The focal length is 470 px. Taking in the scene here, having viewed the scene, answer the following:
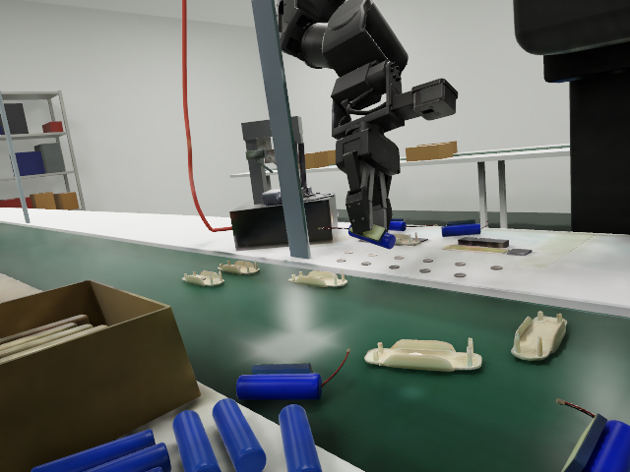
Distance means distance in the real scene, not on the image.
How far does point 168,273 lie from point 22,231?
1.394 metres

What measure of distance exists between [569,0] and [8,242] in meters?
1.720

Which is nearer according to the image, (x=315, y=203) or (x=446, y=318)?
(x=446, y=318)

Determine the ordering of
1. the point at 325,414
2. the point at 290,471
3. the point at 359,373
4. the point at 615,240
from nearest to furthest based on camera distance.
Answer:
the point at 290,471, the point at 325,414, the point at 359,373, the point at 615,240

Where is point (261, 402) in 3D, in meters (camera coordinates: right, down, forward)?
(-0.042, 0.132, 0.371)

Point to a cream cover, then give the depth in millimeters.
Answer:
(232, 268), 791 millimeters

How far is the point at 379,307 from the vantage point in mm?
554

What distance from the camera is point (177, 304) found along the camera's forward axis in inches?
25.91

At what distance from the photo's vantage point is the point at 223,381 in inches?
16.31

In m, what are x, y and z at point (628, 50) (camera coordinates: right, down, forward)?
(0.444, -0.263, 0.664)

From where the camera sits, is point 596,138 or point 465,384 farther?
point 596,138

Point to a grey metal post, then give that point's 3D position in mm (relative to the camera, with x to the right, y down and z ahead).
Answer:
(278,76), at (-58, -251, 737)

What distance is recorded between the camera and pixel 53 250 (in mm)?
1294

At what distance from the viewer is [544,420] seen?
12.12 inches

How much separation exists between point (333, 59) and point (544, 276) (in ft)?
1.361

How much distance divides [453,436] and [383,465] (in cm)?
5.3

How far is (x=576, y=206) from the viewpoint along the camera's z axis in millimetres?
801

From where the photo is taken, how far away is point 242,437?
0.278m

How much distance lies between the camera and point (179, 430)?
297 mm
